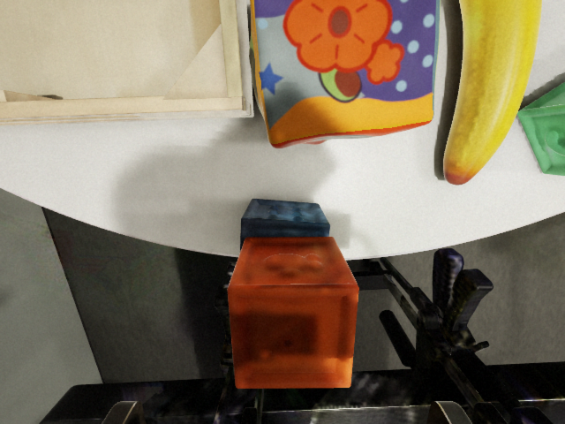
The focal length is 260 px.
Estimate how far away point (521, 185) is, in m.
0.20
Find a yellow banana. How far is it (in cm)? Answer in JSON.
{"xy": [483, 109], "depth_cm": 15.8}
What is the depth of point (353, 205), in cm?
20.7
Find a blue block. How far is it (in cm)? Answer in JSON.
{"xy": [272, 222], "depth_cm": 15.4}
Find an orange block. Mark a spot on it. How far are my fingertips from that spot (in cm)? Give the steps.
Where the fingertips would meet: pixel (286, 383), depth ~ 9.1 cm
Orange block: pixel (312, 314), depth ~ 11.2 cm
Forward = object depth - fingertip depth = 11.2 - 9.1 = 2.1 cm
Right of the fingertips ~ 1.2 cm
Down from the fingertips ~ -1.6 cm
Total distance = sqrt(forward**2 + right**2 + down**2) = sqrt(2.1**2 + 1.2**2 + (-1.6)**2) = 2.9 cm
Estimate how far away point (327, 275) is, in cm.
11.9
